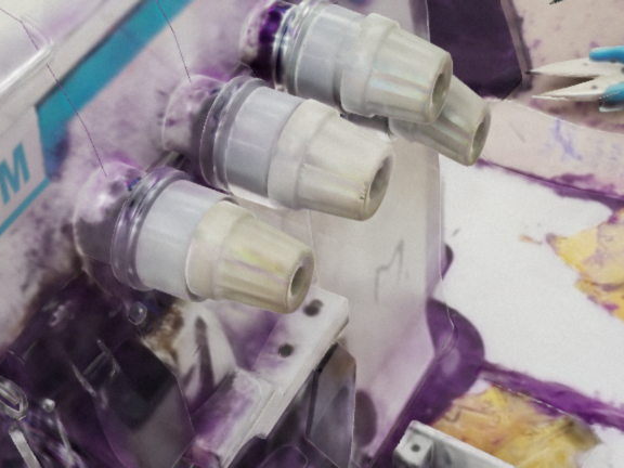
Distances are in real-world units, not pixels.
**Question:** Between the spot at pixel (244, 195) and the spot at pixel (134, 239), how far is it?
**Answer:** 3.6 centimeters.

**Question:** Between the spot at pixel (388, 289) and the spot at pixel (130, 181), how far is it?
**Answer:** 17.3 centimeters.

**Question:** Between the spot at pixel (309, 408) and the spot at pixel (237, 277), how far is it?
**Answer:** 12.6 centimeters.

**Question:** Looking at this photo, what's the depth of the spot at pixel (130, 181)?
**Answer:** 27.7 centimeters.

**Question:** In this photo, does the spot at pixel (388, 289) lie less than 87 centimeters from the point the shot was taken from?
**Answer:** Yes.

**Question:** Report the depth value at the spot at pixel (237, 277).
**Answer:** 26.3 centimeters.

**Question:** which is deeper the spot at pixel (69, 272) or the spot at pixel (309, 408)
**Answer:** The spot at pixel (309, 408).

